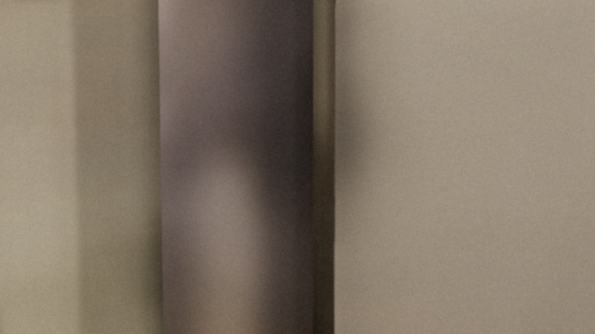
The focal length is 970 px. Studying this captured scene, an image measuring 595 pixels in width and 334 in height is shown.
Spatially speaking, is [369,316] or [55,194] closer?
[369,316]

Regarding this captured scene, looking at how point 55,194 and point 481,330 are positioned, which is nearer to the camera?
point 481,330

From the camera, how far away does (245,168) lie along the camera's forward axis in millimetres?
75

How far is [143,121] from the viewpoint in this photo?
0.092 meters

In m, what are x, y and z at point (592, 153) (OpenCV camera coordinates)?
(0.022, -0.001, 0.071)

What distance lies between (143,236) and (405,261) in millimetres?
31

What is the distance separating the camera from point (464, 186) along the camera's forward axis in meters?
0.071

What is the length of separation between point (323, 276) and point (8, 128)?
0.033 metres

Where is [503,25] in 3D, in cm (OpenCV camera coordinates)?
(1.5, -1.0, 7.1)

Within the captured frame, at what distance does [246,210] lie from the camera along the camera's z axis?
0.248 feet

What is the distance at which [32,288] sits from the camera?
0.302 feet

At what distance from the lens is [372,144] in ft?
0.232

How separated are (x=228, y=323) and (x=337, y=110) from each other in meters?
0.019

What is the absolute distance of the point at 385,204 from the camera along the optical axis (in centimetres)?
7.1

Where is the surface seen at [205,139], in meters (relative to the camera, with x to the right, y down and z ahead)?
(-0.007, -0.002, 0.075)

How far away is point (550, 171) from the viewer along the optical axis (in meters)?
0.071

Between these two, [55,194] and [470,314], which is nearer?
[470,314]

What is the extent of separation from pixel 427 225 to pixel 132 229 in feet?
0.108

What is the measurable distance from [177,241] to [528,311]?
2.7 cm

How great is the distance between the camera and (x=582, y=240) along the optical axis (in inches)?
2.82
